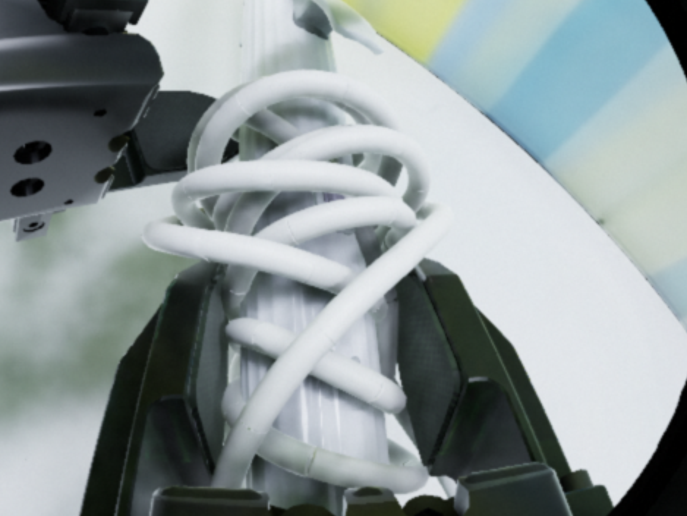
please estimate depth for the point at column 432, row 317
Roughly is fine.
Measured from the camera, the point at column 432, row 317 is 3 inches away.

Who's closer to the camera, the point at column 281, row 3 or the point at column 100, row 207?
Of the point at column 281, row 3 and the point at column 100, row 207, the lower depth value goes to the point at column 281, row 3.

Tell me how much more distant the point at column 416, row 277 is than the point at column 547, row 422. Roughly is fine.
Measured from the camera, the point at column 416, row 277 sits behind the point at column 547, row 422 by 1 inch.

